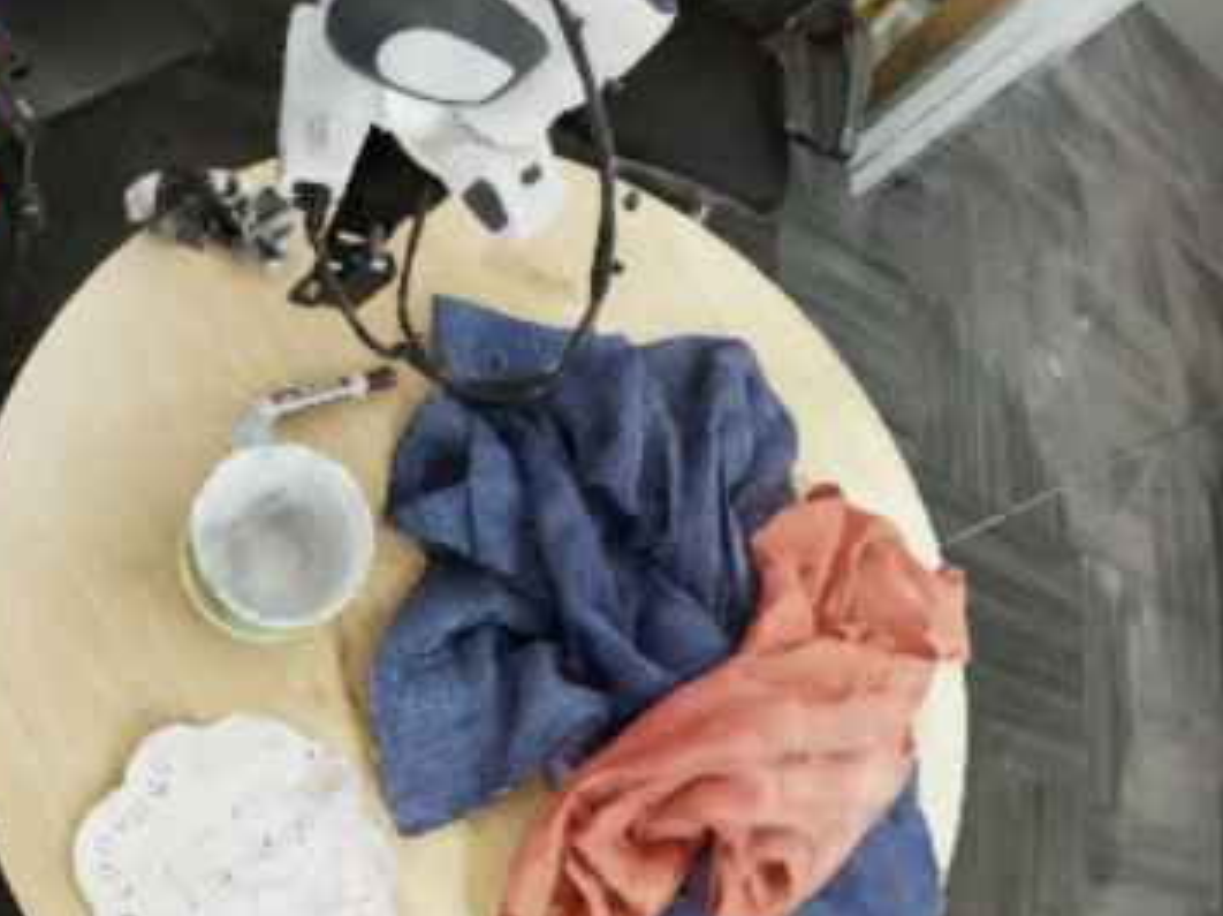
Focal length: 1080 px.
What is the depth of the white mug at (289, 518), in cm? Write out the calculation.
True size ≈ 13.2 cm
Edges: (231, 635), (322, 453)
Size in the image = √((322 − 231)² + (635 − 453)²) = 203 px
Depth = focal length × true size ÷ size in the image = 1080 × 13.2 ÷ 203 = 70.2 cm
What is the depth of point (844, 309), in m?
2.23
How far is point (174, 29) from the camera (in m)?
0.75
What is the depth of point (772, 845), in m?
0.74
